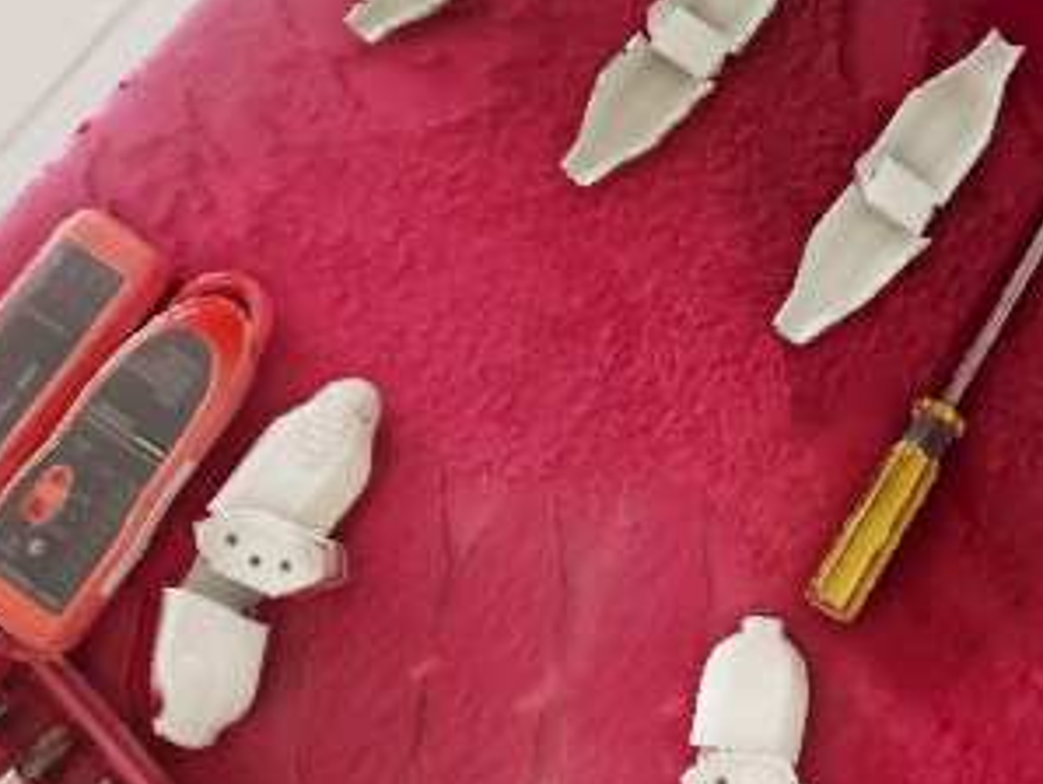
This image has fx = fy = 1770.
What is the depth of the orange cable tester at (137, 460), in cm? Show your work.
Actual size ~ 4.1 cm
Endpoints: (70, 411), (178, 490)
Size in the image = sqrt((178 - 70)**2 + (490 - 411)**2) = 134 px
Distance from the camera = focal length * actual size / size in the image = 1770 * 4.1 / 134 = 54.2 cm
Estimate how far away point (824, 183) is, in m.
0.602
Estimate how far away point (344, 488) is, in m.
0.571
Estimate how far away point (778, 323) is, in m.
0.580
